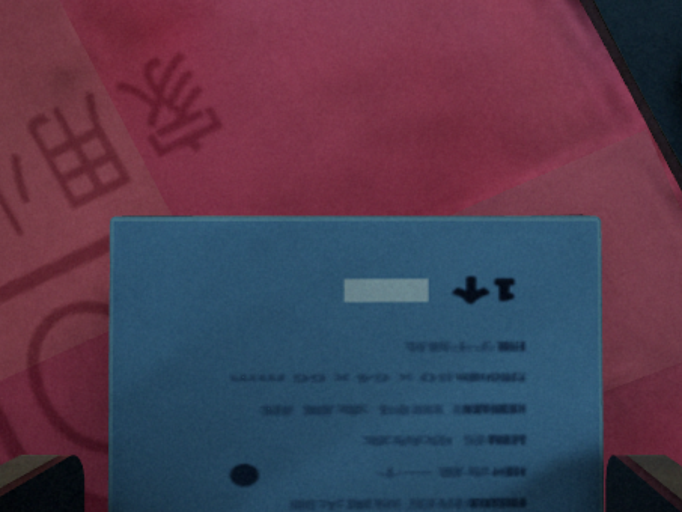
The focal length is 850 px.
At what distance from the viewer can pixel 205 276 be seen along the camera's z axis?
12.2 cm

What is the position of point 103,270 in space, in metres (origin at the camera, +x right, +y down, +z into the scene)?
(-0.053, 0.003, 0.195)

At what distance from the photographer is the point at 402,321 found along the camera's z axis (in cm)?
12.1

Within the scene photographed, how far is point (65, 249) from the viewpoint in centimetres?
19.6

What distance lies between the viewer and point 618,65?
0.189m

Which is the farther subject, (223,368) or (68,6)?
(68,6)

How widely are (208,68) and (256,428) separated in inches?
3.95

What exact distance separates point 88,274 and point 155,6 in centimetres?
6.2

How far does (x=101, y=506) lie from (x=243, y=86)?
10.0cm

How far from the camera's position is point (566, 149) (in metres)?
0.190

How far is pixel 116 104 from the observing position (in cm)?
19.6

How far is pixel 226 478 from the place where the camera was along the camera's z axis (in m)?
0.121

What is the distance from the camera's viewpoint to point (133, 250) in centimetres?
12.2

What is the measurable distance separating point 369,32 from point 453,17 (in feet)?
0.063

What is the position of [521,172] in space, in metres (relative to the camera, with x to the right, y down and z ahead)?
(0.041, -0.019, 0.190)

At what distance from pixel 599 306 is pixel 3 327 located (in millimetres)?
137

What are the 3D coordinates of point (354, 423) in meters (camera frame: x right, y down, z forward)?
(0.002, 0.024, 0.120)

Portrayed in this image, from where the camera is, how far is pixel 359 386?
121 millimetres

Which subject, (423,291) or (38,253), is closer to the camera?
(423,291)

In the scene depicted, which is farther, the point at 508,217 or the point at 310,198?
the point at 310,198

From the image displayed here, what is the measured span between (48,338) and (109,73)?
0.201 feet
